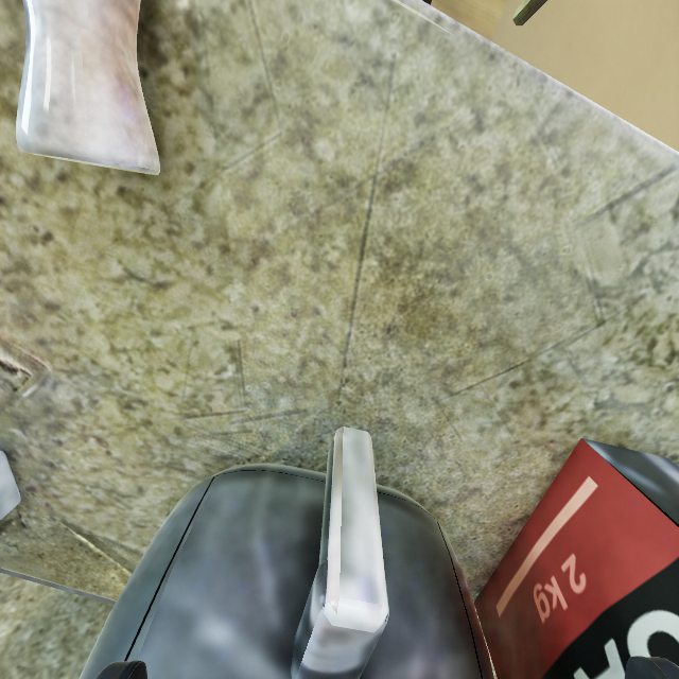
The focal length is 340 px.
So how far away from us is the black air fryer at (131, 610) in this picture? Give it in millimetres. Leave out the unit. 198
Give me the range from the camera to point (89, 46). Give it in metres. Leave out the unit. 0.156
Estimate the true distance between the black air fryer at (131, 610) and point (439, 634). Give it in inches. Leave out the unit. 7.2
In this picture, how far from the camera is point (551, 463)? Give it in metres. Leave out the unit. 0.310
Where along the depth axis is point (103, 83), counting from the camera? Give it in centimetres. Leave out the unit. 16.2
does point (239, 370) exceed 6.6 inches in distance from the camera yes
